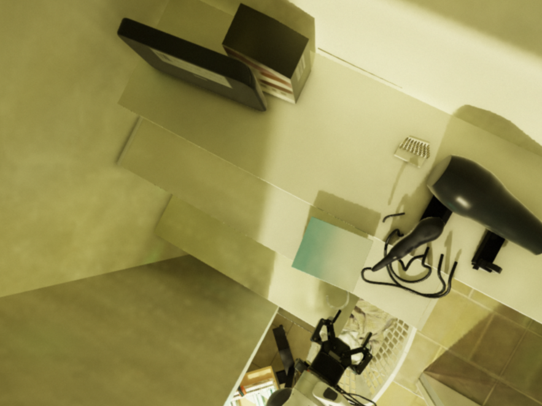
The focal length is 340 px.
Query: Report the depth value at the black rounded slab seen at (223, 80). Give it in centimeters. Answer in JSON.
Result: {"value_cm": 61}
Query: Give me the depth of the brush seen at (408, 152). Give it in centimeters. Answer in JSON.
Result: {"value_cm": 67}
Query: Is distance camera to the white laundry basket seen at (361, 390) smaller than 300 cm? Answer in JSON.
Result: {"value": true}
Query: How far does the camera sit from the small carton seen at (281, 75)? Give it in centimeters. Answer in JSON.
Result: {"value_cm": 59}
Query: camera to the surface at (147, 72) distance pls
Give it in centimeters. Answer in JSON.
Result: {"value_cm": 77}
Query: camera distance: the surface at (282, 365) less than the surface at (181, 259)? Answer in JSON.
Result: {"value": false}
